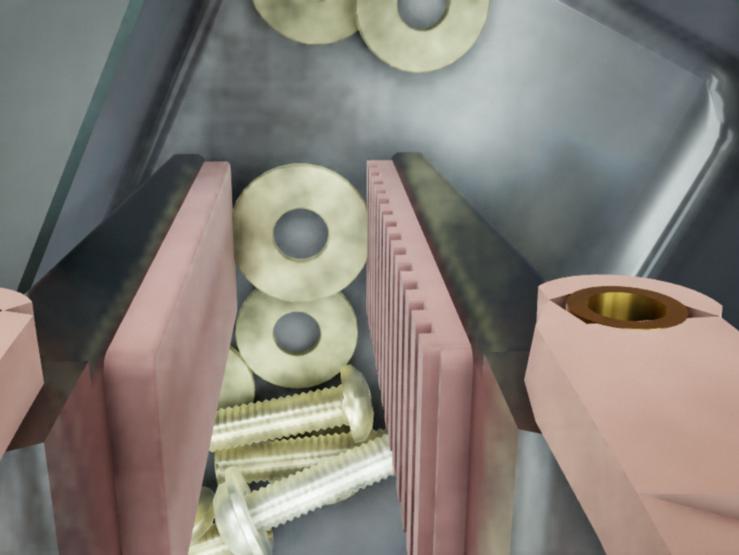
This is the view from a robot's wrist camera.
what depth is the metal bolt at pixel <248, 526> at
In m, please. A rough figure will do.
0.12

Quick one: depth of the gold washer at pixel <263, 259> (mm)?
109

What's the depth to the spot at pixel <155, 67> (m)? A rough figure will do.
0.10

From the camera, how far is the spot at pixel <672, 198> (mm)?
125

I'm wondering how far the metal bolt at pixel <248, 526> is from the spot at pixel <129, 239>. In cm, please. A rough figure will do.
6

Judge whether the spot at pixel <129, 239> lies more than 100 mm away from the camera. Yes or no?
no

